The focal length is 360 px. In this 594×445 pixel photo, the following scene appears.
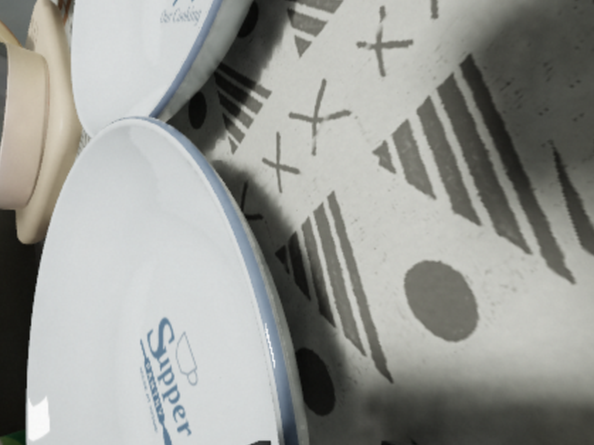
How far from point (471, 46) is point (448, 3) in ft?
0.041

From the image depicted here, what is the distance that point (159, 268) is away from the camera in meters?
0.160

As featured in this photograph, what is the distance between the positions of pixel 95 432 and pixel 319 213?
169 millimetres

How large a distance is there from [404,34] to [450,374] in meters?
0.079

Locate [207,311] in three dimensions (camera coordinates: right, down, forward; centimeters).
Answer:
(-3.3, 3.2, 13.2)

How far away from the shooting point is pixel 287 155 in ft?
0.369

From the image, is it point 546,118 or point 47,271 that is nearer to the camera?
point 546,118

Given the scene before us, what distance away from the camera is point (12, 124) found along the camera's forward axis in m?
0.258

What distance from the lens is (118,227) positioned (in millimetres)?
171

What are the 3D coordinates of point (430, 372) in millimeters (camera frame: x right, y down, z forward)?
(28, 32, 81)

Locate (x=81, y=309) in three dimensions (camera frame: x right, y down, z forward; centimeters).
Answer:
(-11.6, 4.6, 18.9)

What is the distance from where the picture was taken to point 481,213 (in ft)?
0.251

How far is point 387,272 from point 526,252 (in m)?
0.028

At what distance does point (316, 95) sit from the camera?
10.7 centimetres

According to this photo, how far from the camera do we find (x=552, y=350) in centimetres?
6.8

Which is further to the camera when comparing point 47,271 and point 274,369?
point 47,271

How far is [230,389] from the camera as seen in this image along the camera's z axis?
12.0cm

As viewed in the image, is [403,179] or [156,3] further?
[156,3]

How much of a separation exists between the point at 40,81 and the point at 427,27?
308 mm

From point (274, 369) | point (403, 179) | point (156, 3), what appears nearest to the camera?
point (274, 369)

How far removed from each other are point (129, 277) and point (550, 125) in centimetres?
17.7

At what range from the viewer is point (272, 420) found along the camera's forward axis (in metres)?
0.105

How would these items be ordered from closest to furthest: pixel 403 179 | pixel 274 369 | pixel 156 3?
1. pixel 274 369
2. pixel 403 179
3. pixel 156 3
